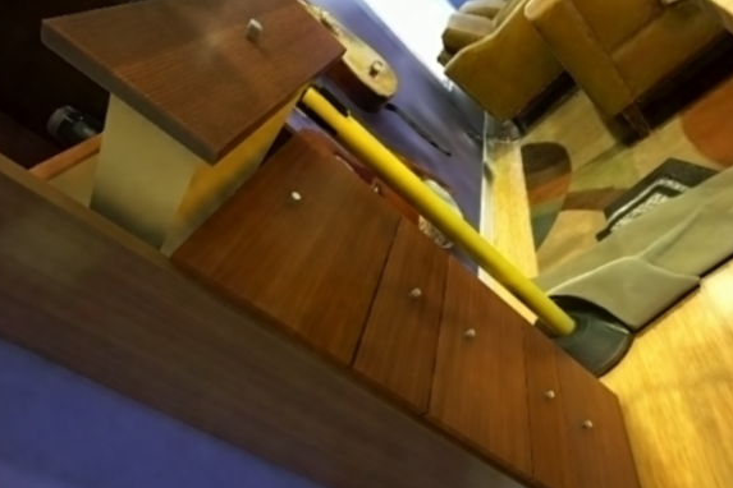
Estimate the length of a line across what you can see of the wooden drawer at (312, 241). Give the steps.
Physical span ~ 22.3 cm
Edges: (233, 192), (377, 281)
Span in pixels = sqrt((377 - 233)**2 + (281 - 192)**2) = 169 px
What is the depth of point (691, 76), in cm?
144.5
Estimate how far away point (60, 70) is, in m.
0.615
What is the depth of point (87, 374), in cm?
59.1
